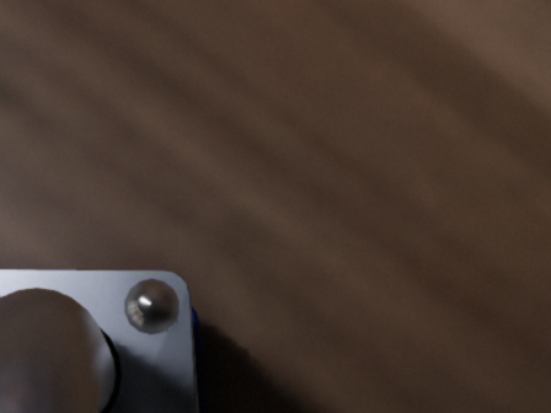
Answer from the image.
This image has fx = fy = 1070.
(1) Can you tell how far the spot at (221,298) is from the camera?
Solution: Looks like 0.128 metres.
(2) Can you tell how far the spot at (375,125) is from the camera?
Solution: Looks like 0.135 metres.
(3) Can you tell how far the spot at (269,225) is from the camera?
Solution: Looks like 0.131 metres.
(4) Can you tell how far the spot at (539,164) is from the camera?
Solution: Looks like 0.136 metres.
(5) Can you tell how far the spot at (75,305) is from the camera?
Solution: Looks like 0.065 metres.
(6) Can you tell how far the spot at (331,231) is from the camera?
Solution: Looks like 0.131 metres.
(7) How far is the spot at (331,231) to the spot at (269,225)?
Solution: I get 0.007 metres.
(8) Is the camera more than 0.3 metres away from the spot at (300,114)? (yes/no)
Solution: no
